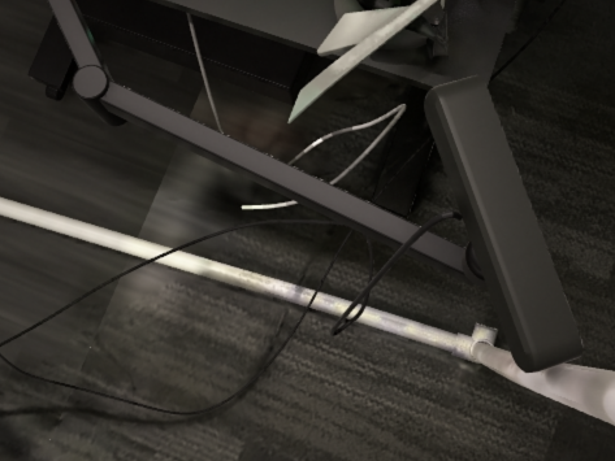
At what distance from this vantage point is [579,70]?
170.0 centimetres

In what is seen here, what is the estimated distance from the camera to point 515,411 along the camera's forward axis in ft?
5.250

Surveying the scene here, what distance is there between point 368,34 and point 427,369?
0.905 m

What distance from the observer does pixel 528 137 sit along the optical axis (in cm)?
168.5

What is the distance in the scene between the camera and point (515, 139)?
1686 mm

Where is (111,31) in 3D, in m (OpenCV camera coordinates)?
(-0.360, -0.365, 1.663)

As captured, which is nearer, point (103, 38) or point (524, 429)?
point (524, 429)

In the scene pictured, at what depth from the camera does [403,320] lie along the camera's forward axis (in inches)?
63.44

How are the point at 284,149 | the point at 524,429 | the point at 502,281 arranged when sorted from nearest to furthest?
the point at 502,281 → the point at 524,429 → the point at 284,149

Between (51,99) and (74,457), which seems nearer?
(74,457)

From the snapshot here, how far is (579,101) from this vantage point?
5.543ft

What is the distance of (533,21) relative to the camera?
172.4 cm

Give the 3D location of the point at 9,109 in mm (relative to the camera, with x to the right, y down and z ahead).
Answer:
(-583, -237, 1778)

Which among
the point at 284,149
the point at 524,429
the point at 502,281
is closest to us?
the point at 502,281

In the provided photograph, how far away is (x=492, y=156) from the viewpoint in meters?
0.519

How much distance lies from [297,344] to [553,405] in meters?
0.467

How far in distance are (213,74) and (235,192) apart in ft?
0.733

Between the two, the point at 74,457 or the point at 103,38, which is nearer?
the point at 74,457

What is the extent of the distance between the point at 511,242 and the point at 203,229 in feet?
4.049

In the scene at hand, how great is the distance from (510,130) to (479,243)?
1217 mm

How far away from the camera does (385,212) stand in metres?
0.638

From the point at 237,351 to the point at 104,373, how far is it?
249 millimetres

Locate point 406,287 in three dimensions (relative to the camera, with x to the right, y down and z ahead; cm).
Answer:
(18.0, 10.4, 165.4)
